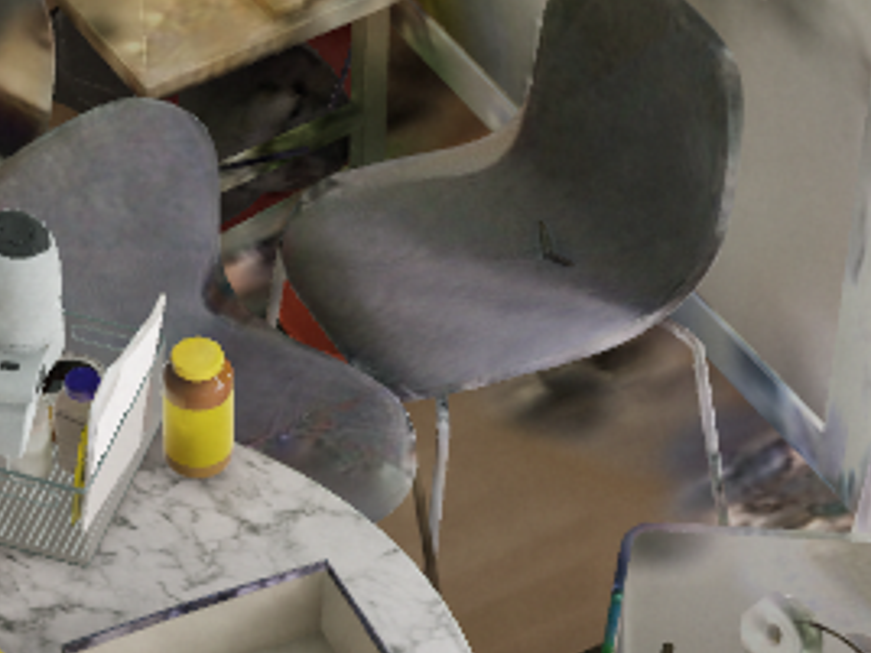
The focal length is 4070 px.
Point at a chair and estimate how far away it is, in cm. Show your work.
Pixel: (609, 157)
Edges: (280, 245), (717, 259)
Apparent size = sqrt((717 - 280)**2 + (259 - 245)**2) = 437 px
Actual size ~ 55.9 cm
Depth = focal length * actual size / apparent size = 4070 * 55.9 / 437 = 520.6 cm
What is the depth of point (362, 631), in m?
4.235
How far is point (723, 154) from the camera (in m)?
4.905
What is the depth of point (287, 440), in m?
4.938
